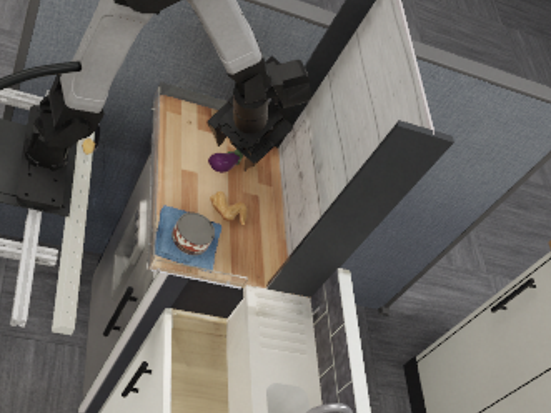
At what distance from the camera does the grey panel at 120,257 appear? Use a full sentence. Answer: Looking through the camera, the grey panel at 120,257 is about 1.55 meters away.
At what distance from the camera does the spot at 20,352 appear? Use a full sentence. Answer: Looking through the camera, the spot at 20,352 is about 1.65 meters away.
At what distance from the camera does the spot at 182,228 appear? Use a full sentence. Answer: Looking through the camera, the spot at 182,228 is about 1.23 meters away.
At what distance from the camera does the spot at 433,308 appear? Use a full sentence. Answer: Looking through the camera, the spot at 433,308 is about 2.31 meters away.
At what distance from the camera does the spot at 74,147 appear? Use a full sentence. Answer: Looking through the camera, the spot at 74,147 is about 1.26 meters away.
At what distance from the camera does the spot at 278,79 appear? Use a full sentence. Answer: Looking through the camera, the spot at 278,79 is about 1.21 meters away.
